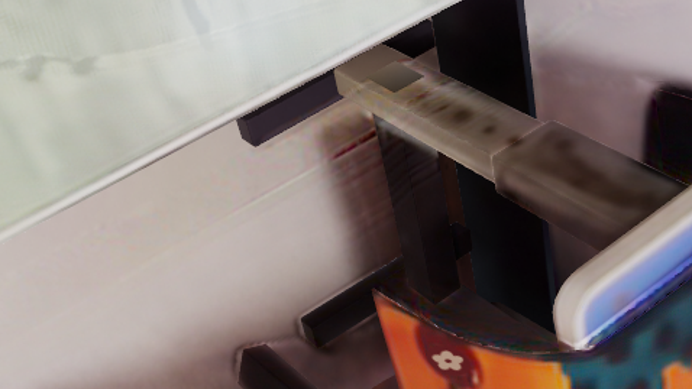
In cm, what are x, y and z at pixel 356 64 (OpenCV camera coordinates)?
(1.0, -12.3, 99.3)

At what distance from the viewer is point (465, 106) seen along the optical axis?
2.964 ft

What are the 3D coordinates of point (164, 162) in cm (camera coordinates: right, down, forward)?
(-16.5, -2.9, 95.8)

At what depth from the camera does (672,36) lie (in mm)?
825

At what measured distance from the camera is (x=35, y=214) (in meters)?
0.354

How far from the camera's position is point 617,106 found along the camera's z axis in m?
0.919

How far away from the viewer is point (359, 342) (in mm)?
1203

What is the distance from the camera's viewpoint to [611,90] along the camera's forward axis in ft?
3.003

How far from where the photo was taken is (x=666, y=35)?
2.721ft

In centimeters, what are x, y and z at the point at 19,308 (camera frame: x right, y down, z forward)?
(-28.7, 10.0, 92.9)

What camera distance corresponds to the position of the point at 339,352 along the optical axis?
1190mm

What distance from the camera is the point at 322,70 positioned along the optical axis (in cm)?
40.1
